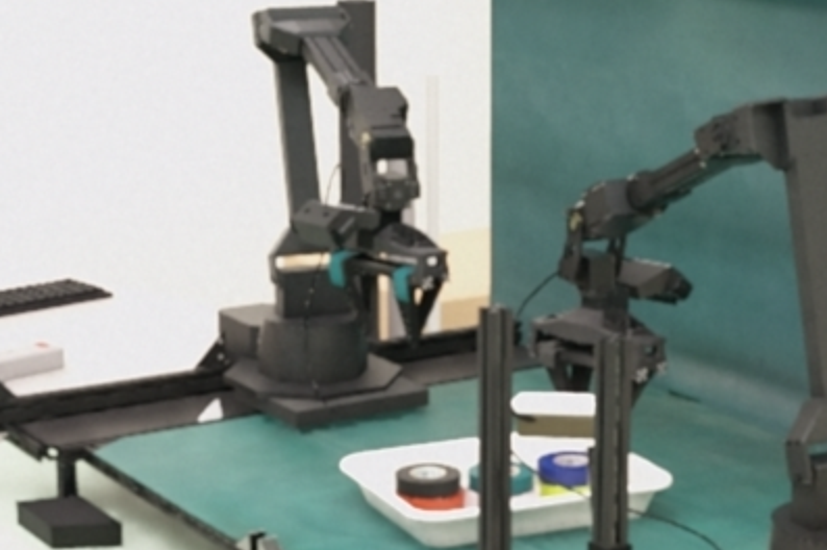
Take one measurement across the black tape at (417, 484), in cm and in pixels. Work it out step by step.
Physical span ≈ 7.0 cm
Edge pixels: (394, 481), (461, 481)
Span in the image = 461 - 394 = 67 px
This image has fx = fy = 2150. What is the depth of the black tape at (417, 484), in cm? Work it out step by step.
Distance = focal length × physical span / span in the image = 2150 × 7.0 / 67 = 224.6 cm
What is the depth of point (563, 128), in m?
2.773
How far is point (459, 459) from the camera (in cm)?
231.6
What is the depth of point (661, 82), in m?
2.586
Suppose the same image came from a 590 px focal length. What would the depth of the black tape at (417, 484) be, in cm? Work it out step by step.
Distance = focal length × physical span / span in the image = 590 × 7.0 / 67 = 61.6 cm
